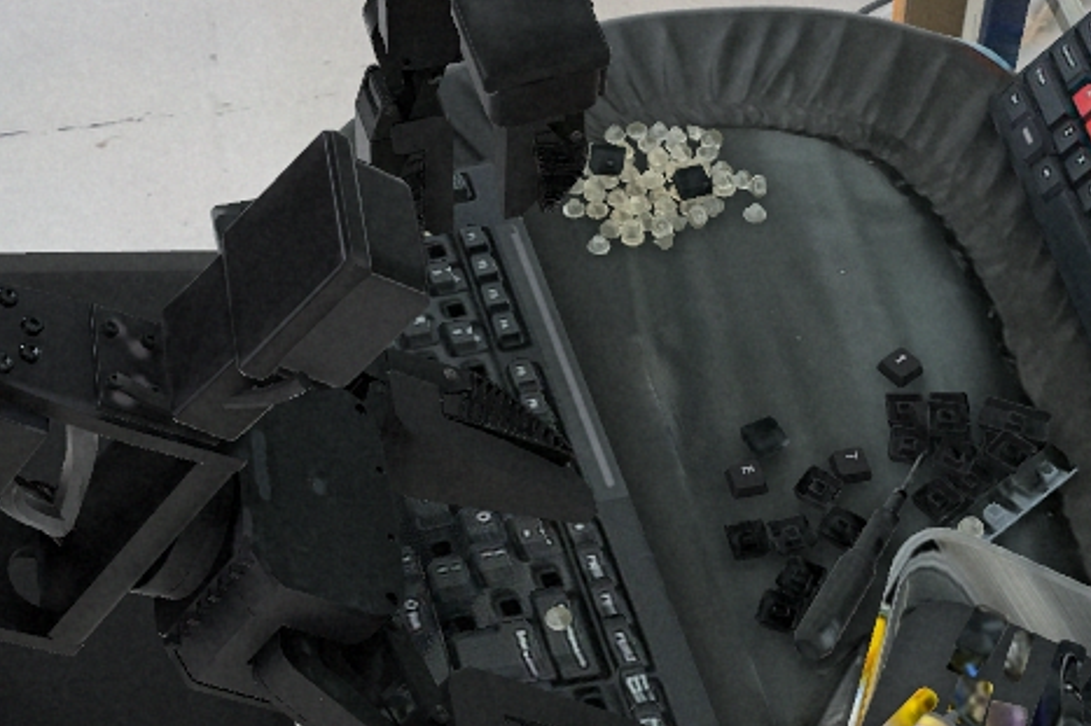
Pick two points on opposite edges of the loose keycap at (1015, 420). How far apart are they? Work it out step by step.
Actual span ≈ 3.1 cm
Edges: (981, 410), (1048, 430)
Apparent span = √((1048 - 981)² + (430 - 410)²) = 70 px
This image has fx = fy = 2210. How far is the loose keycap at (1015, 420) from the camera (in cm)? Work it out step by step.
Distance = focal length · actual span / apparent span = 2210 · 3.1 / 70 = 97.9 cm
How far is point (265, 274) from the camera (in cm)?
54.6
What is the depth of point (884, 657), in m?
0.90
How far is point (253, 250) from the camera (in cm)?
55.5
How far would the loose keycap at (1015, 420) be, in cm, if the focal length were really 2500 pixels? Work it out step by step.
Distance = focal length · actual span / apparent span = 2500 · 3.1 / 70 = 110.7 cm
